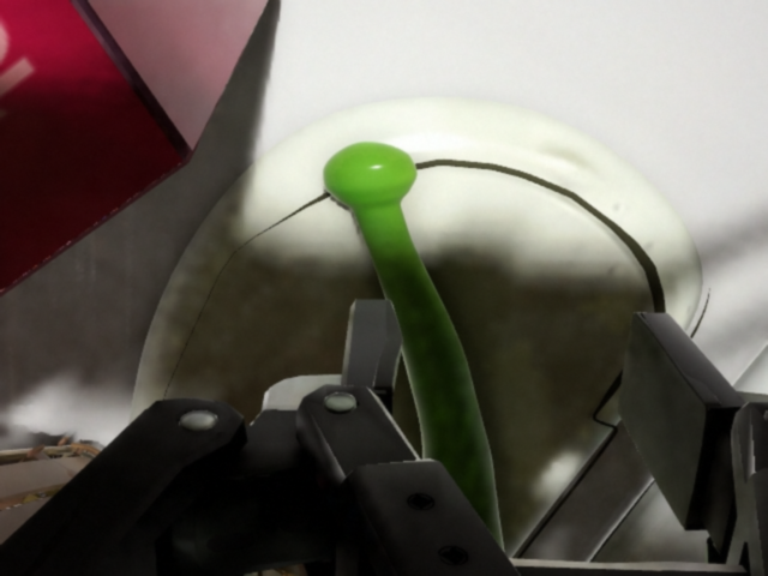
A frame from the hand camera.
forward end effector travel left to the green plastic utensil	55 millimeters
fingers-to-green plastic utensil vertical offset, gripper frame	41 millimeters down
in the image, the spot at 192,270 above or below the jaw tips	above
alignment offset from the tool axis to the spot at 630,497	55 millimeters to the right and 93 millimeters down
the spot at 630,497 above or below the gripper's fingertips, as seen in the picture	below
